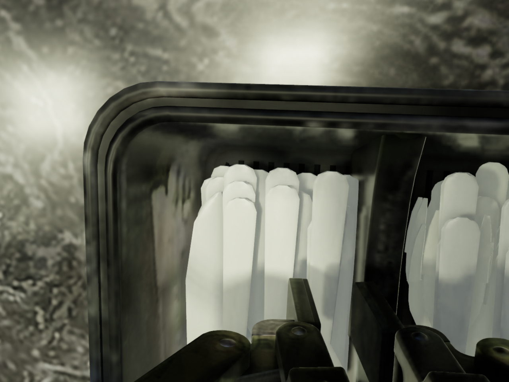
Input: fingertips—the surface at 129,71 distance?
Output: About 141 millimetres
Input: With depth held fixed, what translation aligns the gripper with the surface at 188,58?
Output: 56 millimetres to the left / 91 millimetres up
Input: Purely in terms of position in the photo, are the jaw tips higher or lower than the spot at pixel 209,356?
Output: Higher
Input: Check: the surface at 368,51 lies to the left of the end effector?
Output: No
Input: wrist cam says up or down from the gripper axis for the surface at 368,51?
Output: Up
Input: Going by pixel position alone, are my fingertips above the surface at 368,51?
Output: No
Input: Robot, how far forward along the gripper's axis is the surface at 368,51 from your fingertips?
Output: About 57 millimetres
